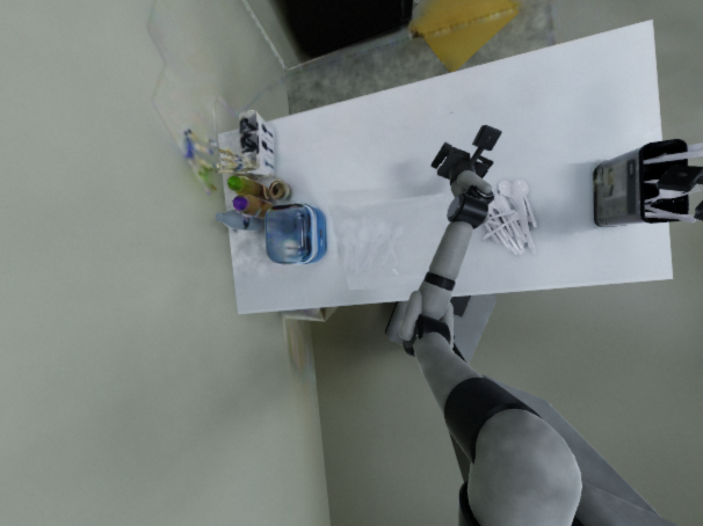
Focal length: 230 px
Q: For the surface at (544, 516) and the purple capped sauce bottle at (259, 206), whose distance to the camera is larger?
A: the purple capped sauce bottle at (259, 206)
Q: For the green capped sauce bottle at (252, 184) and the surface at (471, 472), whose distance to the camera is larger?
A: the green capped sauce bottle at (252, 184)
Q: For the white utensil caddy at (261, 132) and the surface at (658, 185), whose distance to the camera is larger?
A: the white utensil caddy at (261, 132)
Q: Tell me the distance from the viewpoint to the blue lidded container at (319, 236). [millimeters]
A: 775 millimetres
Q: Depth ordering question: the surface at (418, 335) in front of the blue domed container at (292, 232) relative to the camera? True or false?
A: true
